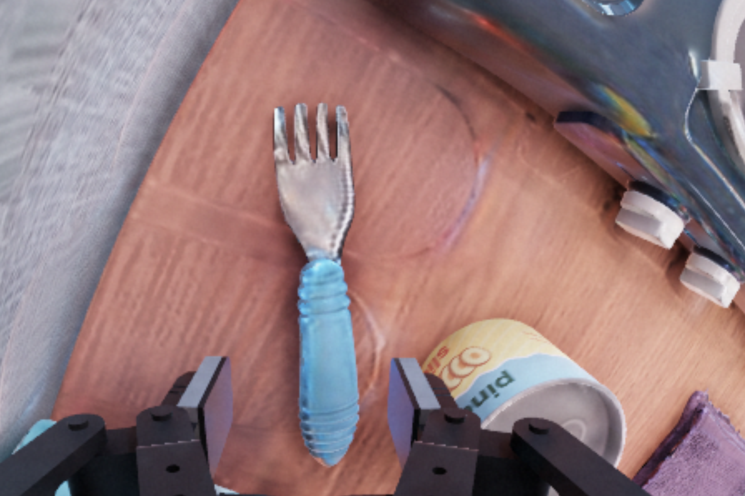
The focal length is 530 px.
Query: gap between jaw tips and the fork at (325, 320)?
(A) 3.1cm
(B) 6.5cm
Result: (A) 3.1cm
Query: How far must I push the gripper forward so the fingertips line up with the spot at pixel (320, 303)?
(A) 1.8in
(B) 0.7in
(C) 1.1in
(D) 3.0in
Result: (C) 1.1in
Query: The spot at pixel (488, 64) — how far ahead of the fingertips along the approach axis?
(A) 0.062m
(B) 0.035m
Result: (B) 0.035m
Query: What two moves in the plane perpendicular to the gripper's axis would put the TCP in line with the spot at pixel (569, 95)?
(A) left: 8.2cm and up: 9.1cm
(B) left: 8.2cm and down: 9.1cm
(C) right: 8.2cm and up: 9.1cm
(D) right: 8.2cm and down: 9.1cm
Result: (C) right: 8.2cm and up: 9.1cm
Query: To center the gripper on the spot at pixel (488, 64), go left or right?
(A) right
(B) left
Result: (A) right
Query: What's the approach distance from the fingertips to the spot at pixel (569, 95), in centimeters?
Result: 1.6cm
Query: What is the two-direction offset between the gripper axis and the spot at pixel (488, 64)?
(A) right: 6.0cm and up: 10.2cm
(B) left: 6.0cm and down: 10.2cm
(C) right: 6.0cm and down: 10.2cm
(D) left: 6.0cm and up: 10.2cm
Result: (A) right: 6.0cm and up: 10.2cm
